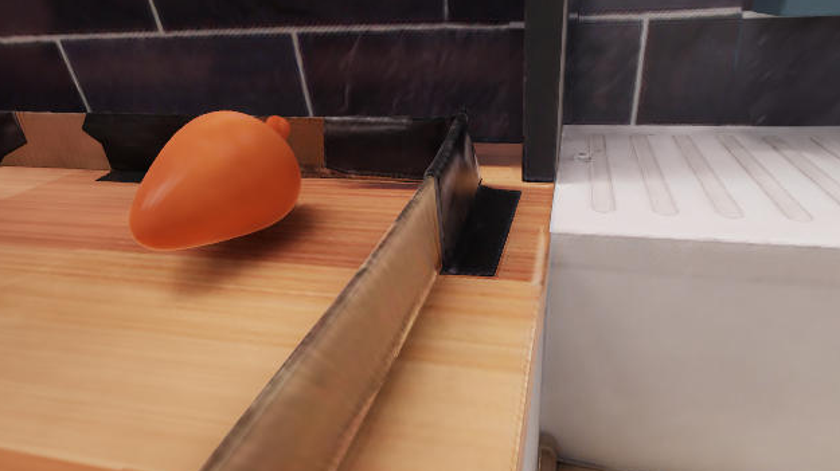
The true width of the orange carrot is 39 millimetres.
The distance from the camera to the orange carrot is 103 millimetres.
